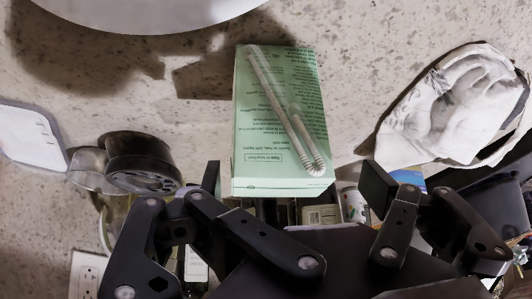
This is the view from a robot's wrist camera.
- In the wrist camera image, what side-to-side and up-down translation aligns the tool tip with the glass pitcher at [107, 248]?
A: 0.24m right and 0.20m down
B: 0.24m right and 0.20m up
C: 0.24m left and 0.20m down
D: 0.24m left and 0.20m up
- C
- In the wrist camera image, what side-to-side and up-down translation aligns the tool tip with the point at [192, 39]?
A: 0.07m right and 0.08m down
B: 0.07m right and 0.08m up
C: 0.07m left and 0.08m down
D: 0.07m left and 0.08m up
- D
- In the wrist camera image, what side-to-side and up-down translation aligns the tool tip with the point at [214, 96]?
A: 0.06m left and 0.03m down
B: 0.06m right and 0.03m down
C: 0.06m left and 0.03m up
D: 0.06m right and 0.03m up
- C
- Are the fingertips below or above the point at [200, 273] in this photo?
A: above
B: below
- A
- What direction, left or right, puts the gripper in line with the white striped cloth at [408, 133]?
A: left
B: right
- B
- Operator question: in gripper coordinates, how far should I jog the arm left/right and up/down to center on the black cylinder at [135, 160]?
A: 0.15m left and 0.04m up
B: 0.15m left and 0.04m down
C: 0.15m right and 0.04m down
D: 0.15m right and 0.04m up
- B
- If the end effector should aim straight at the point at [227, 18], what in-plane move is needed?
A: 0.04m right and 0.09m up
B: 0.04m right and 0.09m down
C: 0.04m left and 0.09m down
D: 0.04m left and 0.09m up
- D
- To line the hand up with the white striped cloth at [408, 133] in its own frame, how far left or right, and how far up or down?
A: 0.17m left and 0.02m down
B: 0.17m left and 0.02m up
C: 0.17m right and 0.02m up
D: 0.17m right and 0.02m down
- D
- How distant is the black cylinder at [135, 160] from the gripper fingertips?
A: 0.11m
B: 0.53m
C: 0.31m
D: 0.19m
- D
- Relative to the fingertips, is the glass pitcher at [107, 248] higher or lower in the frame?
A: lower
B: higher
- A
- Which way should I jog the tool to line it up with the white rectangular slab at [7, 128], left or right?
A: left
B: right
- A
